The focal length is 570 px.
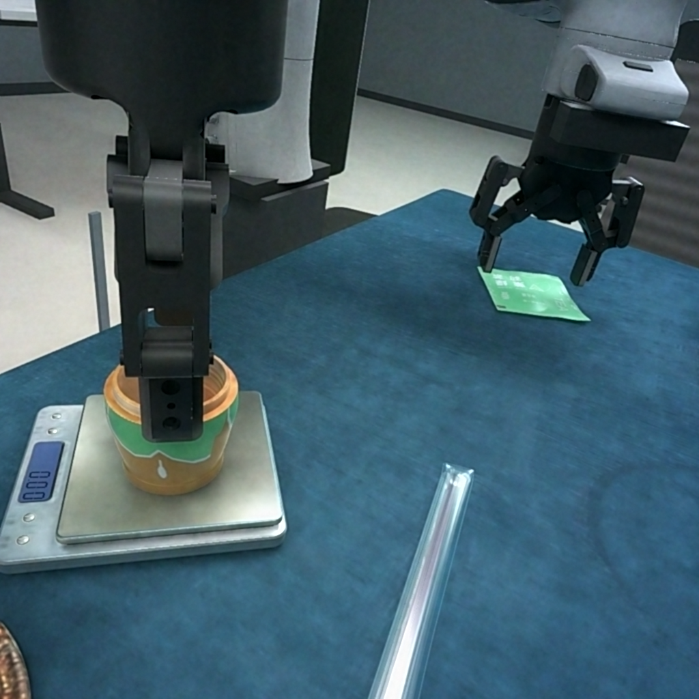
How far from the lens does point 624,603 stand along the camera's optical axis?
0.274 metres

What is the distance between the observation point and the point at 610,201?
1679mm

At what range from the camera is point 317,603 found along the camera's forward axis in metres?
0.250

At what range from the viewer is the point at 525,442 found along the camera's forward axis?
36.8cm

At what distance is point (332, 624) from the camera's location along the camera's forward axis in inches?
9.57

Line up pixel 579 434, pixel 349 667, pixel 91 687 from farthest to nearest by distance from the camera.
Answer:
pixel 579 434
pixel 349 667
pixel 91 687

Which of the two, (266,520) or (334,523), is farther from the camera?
(334,523)

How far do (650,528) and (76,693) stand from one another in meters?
0.292

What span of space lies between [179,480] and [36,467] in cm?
7.6

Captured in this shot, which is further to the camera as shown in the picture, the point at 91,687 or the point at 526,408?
the point at 526,408

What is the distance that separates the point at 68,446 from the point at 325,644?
0.163m

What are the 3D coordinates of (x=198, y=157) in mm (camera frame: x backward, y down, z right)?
(-171, -58, -45)

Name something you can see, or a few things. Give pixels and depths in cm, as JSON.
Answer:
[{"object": "clear wrapped straw", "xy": [429, 577], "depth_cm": 25.8}, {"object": "green sachet", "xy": [507, 298], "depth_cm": 54.7}, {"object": "kitchen scale", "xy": [102, 507], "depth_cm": 25.4}]

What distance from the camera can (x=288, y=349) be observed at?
1.376ft

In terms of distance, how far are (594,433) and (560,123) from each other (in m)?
0.226

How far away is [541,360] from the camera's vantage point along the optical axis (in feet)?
1.516

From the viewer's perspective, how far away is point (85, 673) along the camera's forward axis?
0.695 feet

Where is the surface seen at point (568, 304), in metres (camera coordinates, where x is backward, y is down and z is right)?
(-0.555, -0.044, 0.214)
